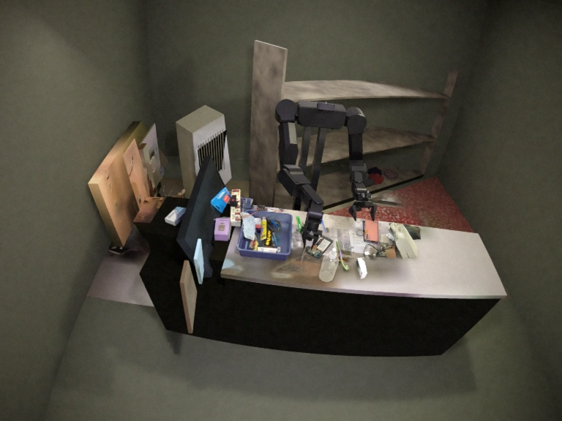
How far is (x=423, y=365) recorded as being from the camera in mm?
1723

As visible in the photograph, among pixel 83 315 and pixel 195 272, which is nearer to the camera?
pixel 195 272

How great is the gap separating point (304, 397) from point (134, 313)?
1346 mm

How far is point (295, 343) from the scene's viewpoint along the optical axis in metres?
1.713

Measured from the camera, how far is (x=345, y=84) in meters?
2.560

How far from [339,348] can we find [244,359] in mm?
633

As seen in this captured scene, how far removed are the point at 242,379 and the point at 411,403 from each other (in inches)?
45.00

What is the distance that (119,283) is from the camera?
2.057m

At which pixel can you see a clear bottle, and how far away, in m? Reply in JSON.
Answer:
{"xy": [330, 265], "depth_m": 1.215}

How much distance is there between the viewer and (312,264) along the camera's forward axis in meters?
1.372

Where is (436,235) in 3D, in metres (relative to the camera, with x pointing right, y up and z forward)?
(0.954, -0.155, 1.601)

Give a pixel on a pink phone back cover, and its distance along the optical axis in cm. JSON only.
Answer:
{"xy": [373, 233], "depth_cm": 155.7}

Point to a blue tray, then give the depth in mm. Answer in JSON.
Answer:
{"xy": [287, 230], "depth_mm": 1539}

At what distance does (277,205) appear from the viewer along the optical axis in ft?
9.538

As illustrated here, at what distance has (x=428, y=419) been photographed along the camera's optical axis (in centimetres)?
139.5

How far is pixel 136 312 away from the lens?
189.0 centimetres

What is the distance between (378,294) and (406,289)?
5.73 inches

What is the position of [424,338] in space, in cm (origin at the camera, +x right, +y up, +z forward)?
(92.4, -82.9, 159.0)

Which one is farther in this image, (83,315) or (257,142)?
(257,142)

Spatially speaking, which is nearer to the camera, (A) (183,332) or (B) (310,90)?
(A) (183,332)
